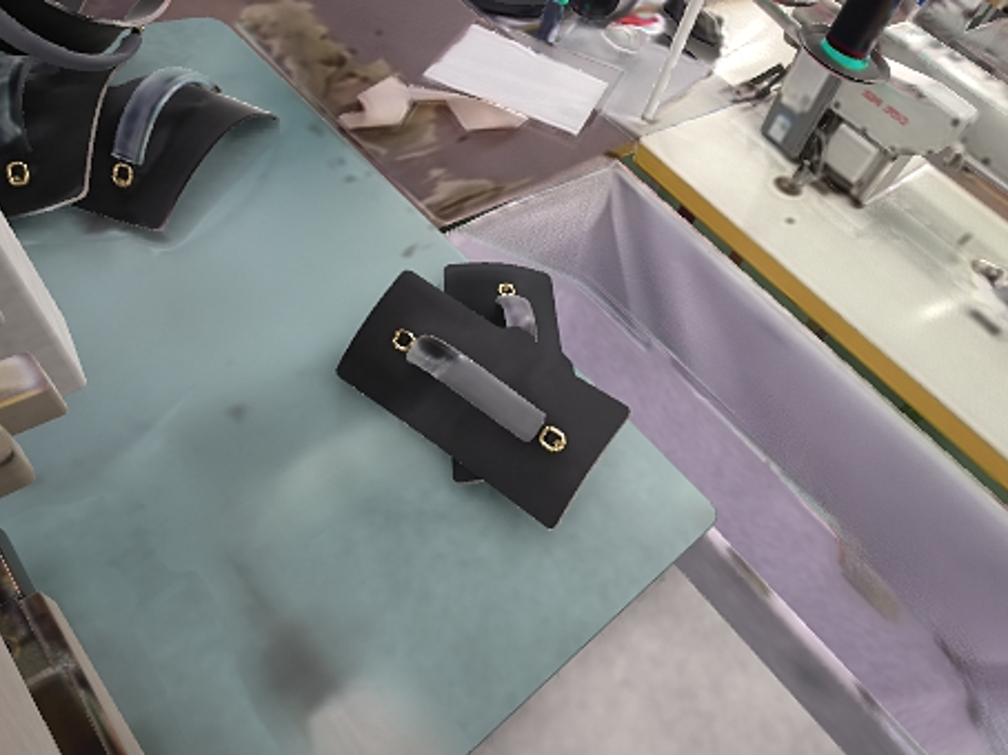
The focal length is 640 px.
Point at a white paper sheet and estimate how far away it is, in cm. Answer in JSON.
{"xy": [485, 61], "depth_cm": 98.7}
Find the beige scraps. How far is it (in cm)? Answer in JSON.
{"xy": [478, 114], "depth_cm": 90.2}
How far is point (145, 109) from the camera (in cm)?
62.3
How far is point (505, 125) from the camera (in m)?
0.904
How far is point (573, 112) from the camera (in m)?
0.971
